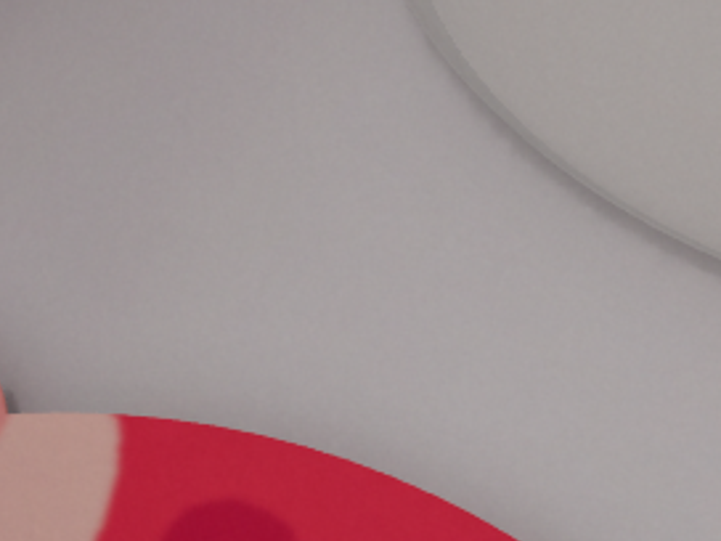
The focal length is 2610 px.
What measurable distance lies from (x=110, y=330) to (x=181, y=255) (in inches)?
0.40

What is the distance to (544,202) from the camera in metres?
0.227

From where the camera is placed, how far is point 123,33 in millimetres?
243

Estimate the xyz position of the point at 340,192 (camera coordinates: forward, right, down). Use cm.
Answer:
(22.8, -0.2, -0.7)

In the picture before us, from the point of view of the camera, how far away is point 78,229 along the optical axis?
225 mm

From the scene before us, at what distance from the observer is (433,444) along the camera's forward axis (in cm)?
20.8

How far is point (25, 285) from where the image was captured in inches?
8.67

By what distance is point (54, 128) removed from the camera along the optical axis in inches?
9.21

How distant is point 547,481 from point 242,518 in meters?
0.025

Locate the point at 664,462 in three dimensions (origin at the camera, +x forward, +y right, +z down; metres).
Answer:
(0.206, 0.024, 0.015)

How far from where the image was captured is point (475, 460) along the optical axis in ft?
0.678

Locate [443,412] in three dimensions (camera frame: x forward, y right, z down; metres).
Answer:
(0.210, 0.007, 0.011)

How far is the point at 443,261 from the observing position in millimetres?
222

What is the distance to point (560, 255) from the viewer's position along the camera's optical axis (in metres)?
0.223
